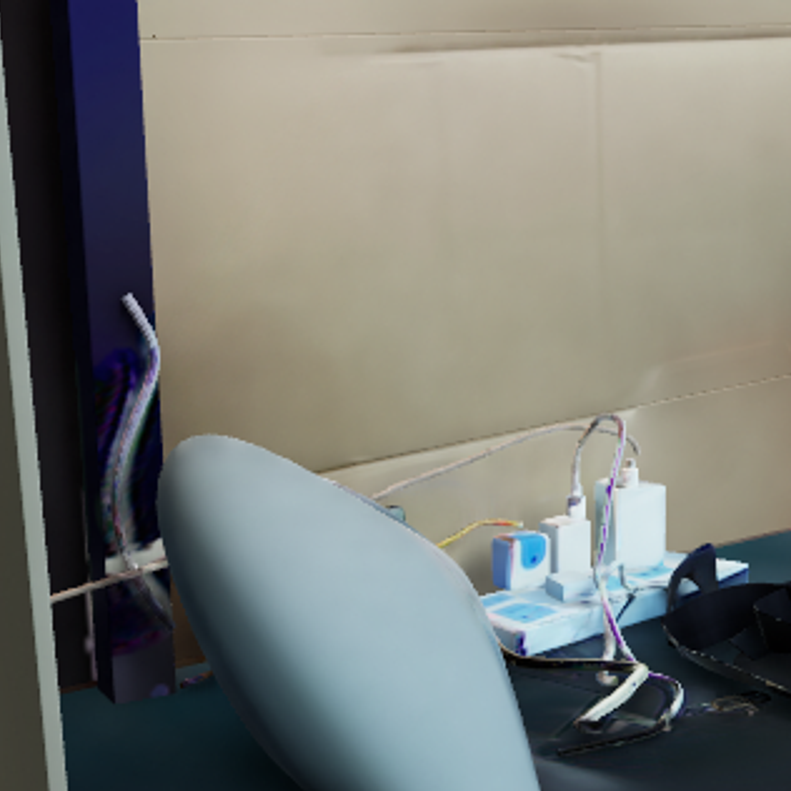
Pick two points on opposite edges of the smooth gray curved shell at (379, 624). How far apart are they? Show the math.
Real span ~ 14.8 cm
Endpoints: (229, 700), (469, 580)
Apparent span = sqrt((469 - 229)**2 + (700 - 580)**2) = 268 px
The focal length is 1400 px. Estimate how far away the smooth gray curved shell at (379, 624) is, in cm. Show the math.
Depth = focal length * real span / apparent span = 1400 * 14.8 / 268 = 77.3 cm
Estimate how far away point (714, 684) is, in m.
0.880
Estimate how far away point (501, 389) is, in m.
1.036
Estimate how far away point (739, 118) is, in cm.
110.3
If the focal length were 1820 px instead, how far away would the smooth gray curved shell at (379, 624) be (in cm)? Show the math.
Depth = focal length * real span / apparent span = 1820 * 14.8 / 268 = 100.5 cm
